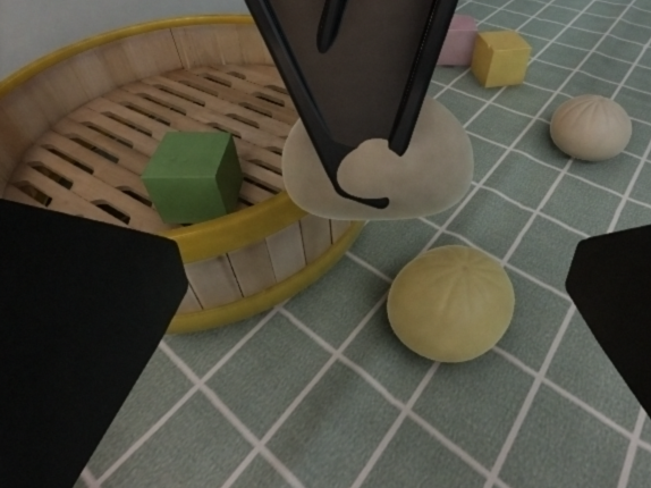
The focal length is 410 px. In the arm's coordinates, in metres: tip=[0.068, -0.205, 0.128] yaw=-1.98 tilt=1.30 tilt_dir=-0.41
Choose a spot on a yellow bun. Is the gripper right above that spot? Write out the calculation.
Yellow bun: pixel (447, 299)
Spot straight below the gripper: (370, 442)
Offset right in the picture ≈ 0.031 m
Offset up in the picture ≈ 0.043 m
Picture right, in the arm's axes = (cos(yaw), sin(yaw)) = (cos(-1.98), sin(-1.98)) = (-0.398, -0.917)
Picture up, in the arm's axes = (-sin(yaw), cos(yaw)) = (0.917, -0.398)
Move = offset right × picture right + offset up × picture up = 0.031 × (-0.398, -0.917) + 0.043 × (0.917, -0.398) = (0.027, -0.046) m
Target = tip + move = (0.068, -0.205) + (0.027, -0.046) = (0.095, -0.251) m
Distance to move = √(0.027² + (-0.046)²) = 0.053 m
Lined up (within 0.02 m)? 0.053 ≥ 0.02, so no
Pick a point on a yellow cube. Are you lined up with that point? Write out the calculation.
Yellow cube: pixel (496, 69)
Spot straight below the gripper: (370, 442)
Offset right in the picture ≈ 0.107 m
Offset up in the picture ≈ 0.266 m
Picture right, in the arm's axes = (cos(yaw), sin(yaw)) = (cos(-1.98), sin(-1.98)) = (-0.398, -0.917)
Picture up, in the arm's axes = (-sin(yaw), cos(yaw)) = (0.917, -0.398)
Move = offset right × picture right + offset up × picture up = 0.107 × (-0.398, -0.917) + 0.266 × (0.917, -0.398) = (0.201, -0.204) m
Target = tip + move = (0.068, -0.205) + (0.201, -0.204) = (0.269, -0.409) m
Distance to move = √(0.201² + (-0.204)²) = 0.286 m
Lined up (within 0.02 m)? 0.286 ≥ 0.02, so no
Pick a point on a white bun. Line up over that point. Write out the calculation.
White bun: pixel (434, 154)
Spot straight below the gripper: (370, 442)
Offset right in the picture ≈ 0.013 m
Offset up in the picture ≈ 0.025 m
Picture right, in the arm's axes = (cos(yaw), sin(yaw)) = (cos(-1.98), sin(-1.98)) = (-0.398, -0.917)
Picture up, in the arm's axes = (-sin(yaw), cos(yaw)) = (0.917, -0.398)
Move = offset right × picture right + offset up × picture up = 0.013 × (-0.398, -0.917) + 0.025 × (0.917, -0.398) = (0.018, -0.022) m
Target = tip + move = (0.068, -0.205) + (0.018, -0.022) = (0.086, -0.227) m
Distance to move = √(0.018² + (-0.022)²) = 0.028 m
Lined up before the move (within 0.02 m)? 0.028 ≥ 0.02, so no
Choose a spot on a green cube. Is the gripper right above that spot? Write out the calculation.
Green cube: pixel (191, 182)
Spot straight below the gripper: (370, 442)
Offset right in the picture ≈ -0.082 m
Offset up in the picture ≈ 0.091 m
Picture right, in the arm's axes = (cos(yaw), sin(yaw)) = (cos(-1.98), sin(-1.98)) = (-0.398, -0.917)
Picture up, in the arm's axes = (-sin(yaw), cos(yaw)) = (0.917, -0.398)
Move = offset right × picture right + offset up × picture up = -0.082 × (-0.398, -0.917) + 0.091 × (0.917, -0.398) = (0.116, 0.039) m
Target = tip + move = (0.068, -0.205) + (0.116, 0.039) = (0.184, -0.166) m
Distance to move = √(0.116² + 0.039²) = 0.122 m
Lined up (within 0.02 m)? 0.122 ≥ 0.02, so no
